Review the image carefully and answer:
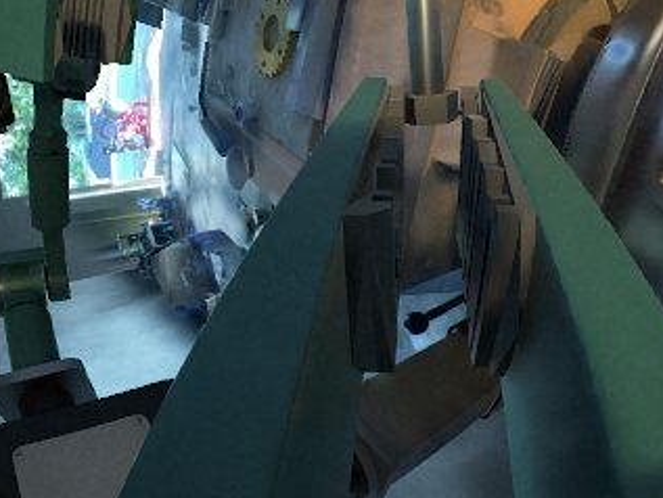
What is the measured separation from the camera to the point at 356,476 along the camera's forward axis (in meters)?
0.462

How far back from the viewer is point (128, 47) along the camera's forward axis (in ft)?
0.386

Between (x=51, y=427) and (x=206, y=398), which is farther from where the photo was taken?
(x=51, y=427)

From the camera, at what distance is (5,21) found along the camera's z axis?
88 mm

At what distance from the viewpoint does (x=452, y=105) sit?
6.9cm

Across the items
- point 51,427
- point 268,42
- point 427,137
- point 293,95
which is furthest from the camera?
point 51,427

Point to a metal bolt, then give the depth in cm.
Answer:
[421, 103], 6.8 cm

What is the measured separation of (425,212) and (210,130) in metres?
0.307

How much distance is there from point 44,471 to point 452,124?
506 millimetres

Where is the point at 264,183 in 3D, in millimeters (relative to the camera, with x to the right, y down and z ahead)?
(-64, -61, 394)

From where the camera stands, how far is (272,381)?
2.4 centimetres

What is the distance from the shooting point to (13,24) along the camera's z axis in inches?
3.42

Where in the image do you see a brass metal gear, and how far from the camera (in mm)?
[268, 57], 335 mm

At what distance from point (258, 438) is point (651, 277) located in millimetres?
199

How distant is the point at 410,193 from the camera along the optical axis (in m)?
0.239

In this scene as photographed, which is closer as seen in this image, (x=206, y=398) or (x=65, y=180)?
(x=206, y=398)

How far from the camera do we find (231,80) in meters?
0.439

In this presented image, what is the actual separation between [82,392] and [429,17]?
0.632 metres

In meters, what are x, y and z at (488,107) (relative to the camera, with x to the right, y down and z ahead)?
(0.023, -0.021, 0.057)
